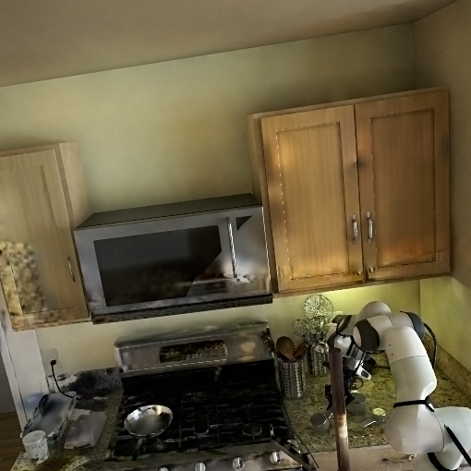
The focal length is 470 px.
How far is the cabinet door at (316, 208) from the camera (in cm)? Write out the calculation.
Actual size ~ 72.3 cm
Edges: (306, 111), (325, 288)
Size in pixels = sqrt((325 - 306)**2 + (288 - 111)**2) = 178 px
Distance = focal length * actual size / size in pixels = 470 * 72.3 / 178 = 190.9 cm
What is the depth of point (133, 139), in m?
2.17
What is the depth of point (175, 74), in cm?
209.9
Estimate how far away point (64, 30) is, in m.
1.28
